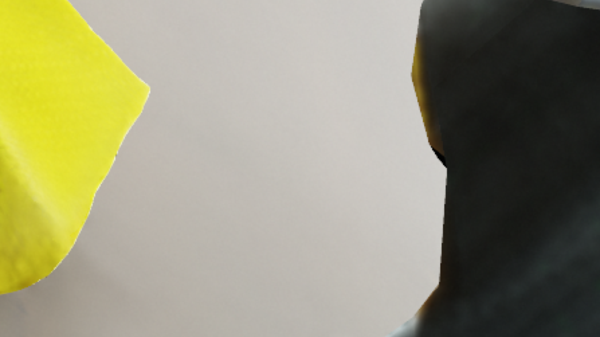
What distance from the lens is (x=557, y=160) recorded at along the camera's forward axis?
0.249m

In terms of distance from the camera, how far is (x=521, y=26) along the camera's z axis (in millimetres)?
256

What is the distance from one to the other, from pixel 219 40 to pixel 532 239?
51.2 centimetres

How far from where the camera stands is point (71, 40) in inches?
24.11

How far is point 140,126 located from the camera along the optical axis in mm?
697

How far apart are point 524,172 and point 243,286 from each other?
1.434ft

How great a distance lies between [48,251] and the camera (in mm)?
582

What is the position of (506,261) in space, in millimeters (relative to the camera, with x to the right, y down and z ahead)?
(15, 7, 249)

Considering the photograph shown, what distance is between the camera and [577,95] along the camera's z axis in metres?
0.249

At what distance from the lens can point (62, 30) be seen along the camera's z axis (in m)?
0.612

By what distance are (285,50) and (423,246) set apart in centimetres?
5.5

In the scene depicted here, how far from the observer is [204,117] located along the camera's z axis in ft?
2.380

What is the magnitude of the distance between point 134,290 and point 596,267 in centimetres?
40.6

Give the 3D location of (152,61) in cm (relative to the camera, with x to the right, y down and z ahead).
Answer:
(-3.1, -2.2, 72.3)

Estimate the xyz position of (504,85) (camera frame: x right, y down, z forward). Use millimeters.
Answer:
(15, -6, 255)

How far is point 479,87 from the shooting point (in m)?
0.256
